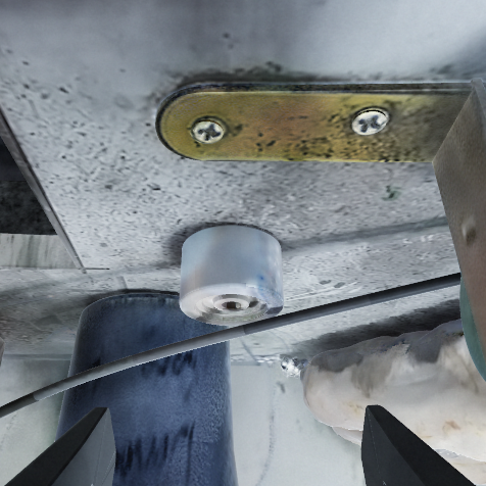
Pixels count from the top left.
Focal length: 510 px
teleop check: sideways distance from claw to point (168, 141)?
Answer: 0.015 m to the left
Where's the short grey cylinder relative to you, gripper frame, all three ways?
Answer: 0.001 m to the left, 0.017 m up, 0.042 m forward
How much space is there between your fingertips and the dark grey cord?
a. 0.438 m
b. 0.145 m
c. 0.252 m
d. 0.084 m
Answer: d. 0.084 m
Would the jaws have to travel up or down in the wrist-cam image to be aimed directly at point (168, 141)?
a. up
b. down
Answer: a. up
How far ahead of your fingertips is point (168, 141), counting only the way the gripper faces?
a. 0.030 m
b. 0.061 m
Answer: a. 0.030 m
